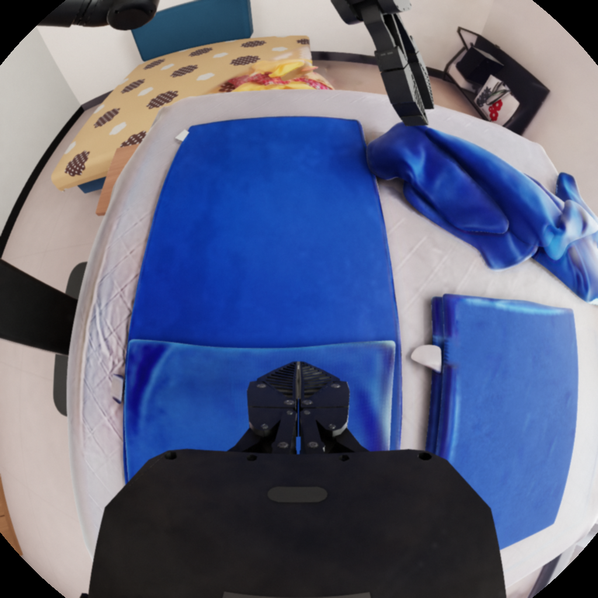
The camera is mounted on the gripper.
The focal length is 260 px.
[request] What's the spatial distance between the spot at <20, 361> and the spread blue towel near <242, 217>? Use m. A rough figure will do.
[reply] Roughly 1.85m
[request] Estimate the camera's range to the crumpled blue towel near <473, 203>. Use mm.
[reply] Roughly 269mm
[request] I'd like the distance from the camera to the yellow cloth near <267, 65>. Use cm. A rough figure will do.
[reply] Roughly 105cm
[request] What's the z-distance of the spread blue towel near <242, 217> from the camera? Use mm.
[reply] Roughly 294mm
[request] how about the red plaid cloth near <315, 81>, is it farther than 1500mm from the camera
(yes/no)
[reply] No
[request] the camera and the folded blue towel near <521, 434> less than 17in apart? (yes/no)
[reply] Yes
